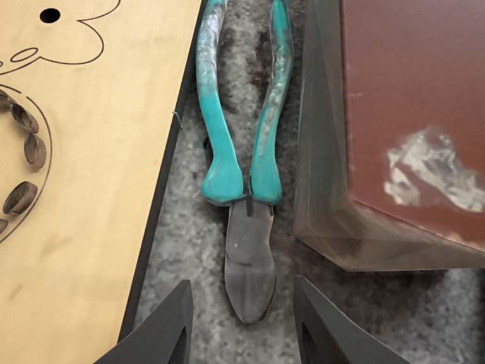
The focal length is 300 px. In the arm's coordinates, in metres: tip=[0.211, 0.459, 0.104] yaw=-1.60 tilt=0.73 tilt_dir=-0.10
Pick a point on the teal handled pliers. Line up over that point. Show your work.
Teal handled pliers: pixel (240, 266)
Spot straight below the gripper: (240, 289)
Gap right in the picture ≈ 0.001 m
Gap up in the picture ≈ 0.009 m
Picture right, in the arm's axes = (cos(yaw), sin(yaw)) = (cos(-1.60), sin(-1.60)) = (-0.029, -1.000)
Picture up, in the arm's axes = (-sin(yaw), cos(yaw)) = (1.000, -0.029)
Move = gap right × picture right + gap up × picture up = 0.001 × (-0.029, -1.000) + 0.009 × (1.000, -0.029) = (0.009, -0.001) m
New position = tip + move = (0.211, 0.459) + (0.009, -0.001) = (0.220, 0.458) m
Length of the move = √(0.009² + (-0.001)²) = 0.009 m
Already lined up (within 0.02 m)? 0.009 < 0.02, so yes
